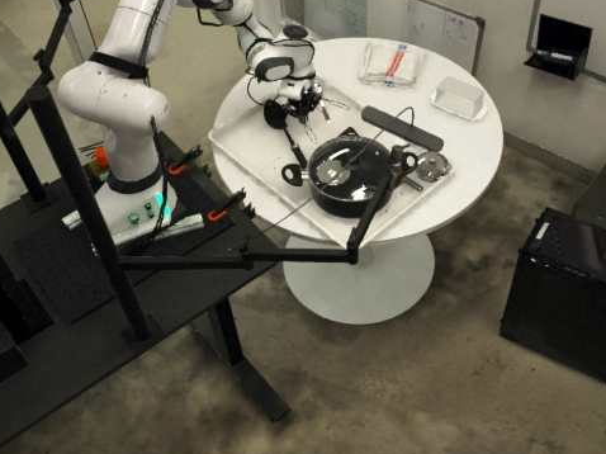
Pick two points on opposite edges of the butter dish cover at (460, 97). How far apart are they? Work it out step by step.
Physical span ~ 15.6 cm
Edges: (436, 87), (481, 106)
Apparent span = sqrt((481 - 436)**2 + (106 - 87)**2) = 49 px
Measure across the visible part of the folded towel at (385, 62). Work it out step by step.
Physical span ~ 16.5 cm
Edges: (363, 60), (413, 65)
Apparent span = sqrt((413 - 363)**2 + (65 - 60)**2) = 50 px
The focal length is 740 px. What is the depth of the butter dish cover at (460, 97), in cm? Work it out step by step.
Distance from the camera = focal length * physical span / apparent span = 740 * 15.6 / 49 = 235.6 cm
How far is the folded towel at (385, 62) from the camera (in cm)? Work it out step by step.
Distance from the camera = focal length * physical span / apparent span = 740 * 16.5 / 50 = 244.2 cm
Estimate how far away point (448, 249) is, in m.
2.903
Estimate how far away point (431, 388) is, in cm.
252.1
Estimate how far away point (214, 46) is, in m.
3.774
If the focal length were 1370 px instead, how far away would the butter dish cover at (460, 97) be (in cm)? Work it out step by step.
Distance from the camera = focal length * physical span / apparent span = 1370 * 15.6 / 49 = 436.2 cm
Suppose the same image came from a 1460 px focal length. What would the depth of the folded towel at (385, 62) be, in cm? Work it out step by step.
Distance from the camera = focal length * physical span / apparent span = 1460 * 16.5 / 50 = 481.8 cm
